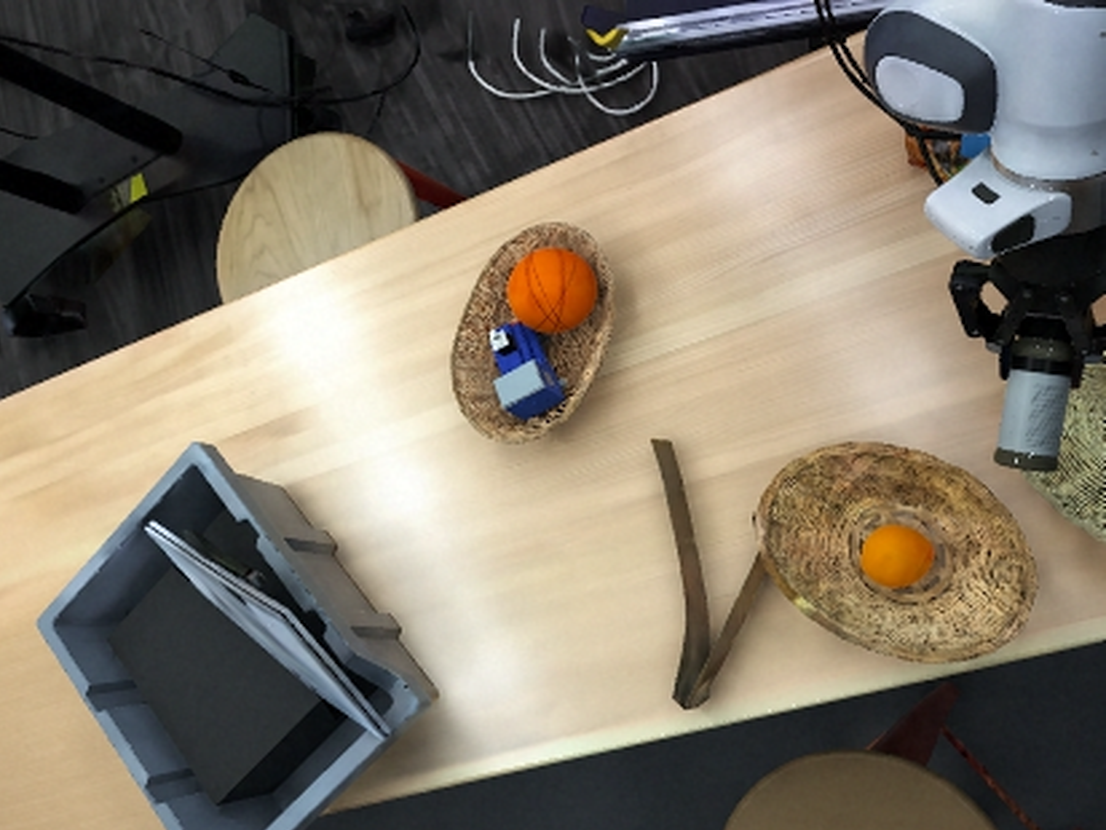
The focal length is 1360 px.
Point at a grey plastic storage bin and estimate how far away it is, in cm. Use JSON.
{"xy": [290, 560], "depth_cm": 133.5}
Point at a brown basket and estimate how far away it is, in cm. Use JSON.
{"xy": [935, 480], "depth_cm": 119.1}
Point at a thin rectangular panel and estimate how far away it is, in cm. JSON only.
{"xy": [255, 614], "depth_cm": 125.9}
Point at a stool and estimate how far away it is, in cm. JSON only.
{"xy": [812, 815], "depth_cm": 152.4}
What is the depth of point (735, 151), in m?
1.339
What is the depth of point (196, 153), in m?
2.632
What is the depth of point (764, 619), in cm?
127.6
